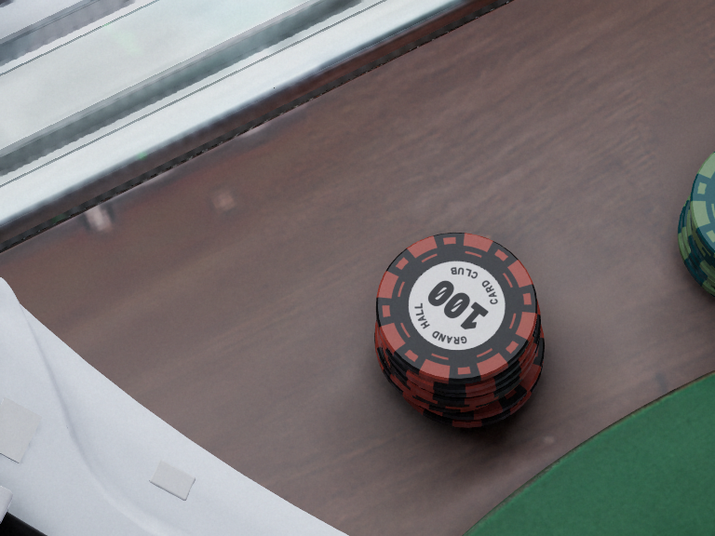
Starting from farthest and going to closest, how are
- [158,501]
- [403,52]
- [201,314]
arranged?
[403,52]
[201,314]
[158,501]

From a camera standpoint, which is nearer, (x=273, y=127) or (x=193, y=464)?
(x=193, y=464)

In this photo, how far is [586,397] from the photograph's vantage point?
716 millimetres

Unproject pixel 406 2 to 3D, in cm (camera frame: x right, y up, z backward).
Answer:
(1.3, 7.2, -76.0)

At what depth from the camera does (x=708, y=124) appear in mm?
748

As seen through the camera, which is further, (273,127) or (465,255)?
(273,127)

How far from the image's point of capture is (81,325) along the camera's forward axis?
28.65 inches

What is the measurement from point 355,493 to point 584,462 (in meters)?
0.058

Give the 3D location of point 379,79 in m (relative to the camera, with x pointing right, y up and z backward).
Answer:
(0.006, 0.051, -0.756)

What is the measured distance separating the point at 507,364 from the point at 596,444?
41 mm

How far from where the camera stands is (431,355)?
0.683 meters

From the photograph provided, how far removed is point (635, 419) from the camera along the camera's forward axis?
0.711 metres

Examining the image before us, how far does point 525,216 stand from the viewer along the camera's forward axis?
0.738 m

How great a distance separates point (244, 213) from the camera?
2.429 feet

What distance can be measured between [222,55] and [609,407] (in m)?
0.146

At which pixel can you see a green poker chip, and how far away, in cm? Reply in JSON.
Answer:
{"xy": [699, 279], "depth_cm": 72.1}

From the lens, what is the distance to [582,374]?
71.9 centimetres

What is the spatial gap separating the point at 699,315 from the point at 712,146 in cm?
5.0
